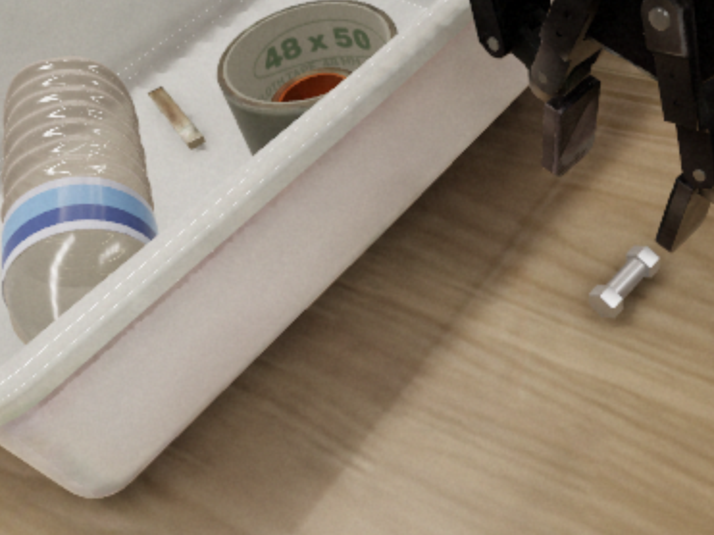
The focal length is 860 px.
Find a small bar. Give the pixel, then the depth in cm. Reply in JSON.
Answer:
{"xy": [181, 127], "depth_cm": 46.3}

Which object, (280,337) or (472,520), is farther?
(280,337)

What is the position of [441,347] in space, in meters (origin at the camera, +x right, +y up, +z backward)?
(0.034, -0.032, -0.340)

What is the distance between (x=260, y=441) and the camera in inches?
13.17

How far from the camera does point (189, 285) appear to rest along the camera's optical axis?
0.301 meters

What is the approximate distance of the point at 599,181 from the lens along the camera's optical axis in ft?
1.232

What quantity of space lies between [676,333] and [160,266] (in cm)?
18.7

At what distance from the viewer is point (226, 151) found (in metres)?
0.452

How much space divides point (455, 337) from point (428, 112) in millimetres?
96

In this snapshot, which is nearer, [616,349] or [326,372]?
[616,349]

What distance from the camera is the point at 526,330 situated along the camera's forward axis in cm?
33.5

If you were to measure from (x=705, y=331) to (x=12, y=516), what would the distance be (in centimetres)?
27.0

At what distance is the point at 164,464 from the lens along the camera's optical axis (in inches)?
13.36

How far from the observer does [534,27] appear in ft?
0.927

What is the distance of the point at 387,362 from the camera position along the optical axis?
34.3cm

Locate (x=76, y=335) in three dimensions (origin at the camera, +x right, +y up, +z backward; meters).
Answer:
(-0.080, -0.019, -0.258)

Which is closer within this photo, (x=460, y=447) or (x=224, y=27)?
(x=460, y=447)

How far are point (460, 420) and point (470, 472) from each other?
21mm
